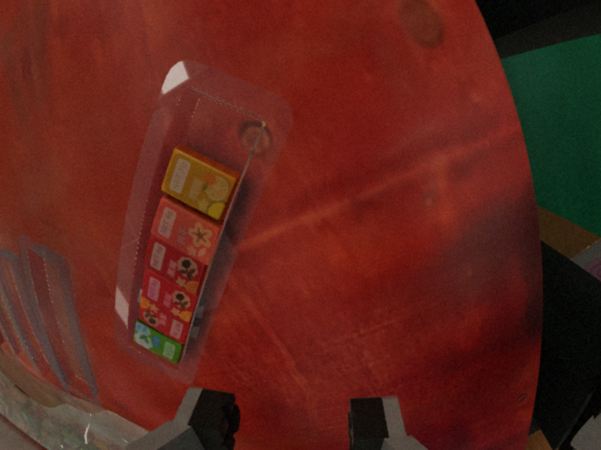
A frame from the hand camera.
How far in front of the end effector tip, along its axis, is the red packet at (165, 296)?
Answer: roughly 2.9 cm
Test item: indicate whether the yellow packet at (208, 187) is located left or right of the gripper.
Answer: left
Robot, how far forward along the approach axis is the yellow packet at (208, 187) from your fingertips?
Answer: roughly 2.9 cm
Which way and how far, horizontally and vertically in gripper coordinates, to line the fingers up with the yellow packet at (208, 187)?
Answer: left by 2.7 cm and up by 6.6 cm
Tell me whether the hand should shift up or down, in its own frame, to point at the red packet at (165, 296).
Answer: up
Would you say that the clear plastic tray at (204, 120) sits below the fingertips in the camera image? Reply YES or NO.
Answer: NO
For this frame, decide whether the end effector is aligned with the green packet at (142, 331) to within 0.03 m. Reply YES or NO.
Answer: NO
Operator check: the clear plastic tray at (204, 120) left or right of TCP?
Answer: left
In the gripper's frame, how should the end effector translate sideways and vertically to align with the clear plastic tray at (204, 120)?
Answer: left by 3.1 cm and up by 8.8 cm
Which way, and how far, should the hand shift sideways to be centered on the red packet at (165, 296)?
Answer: left by 5.4 cm
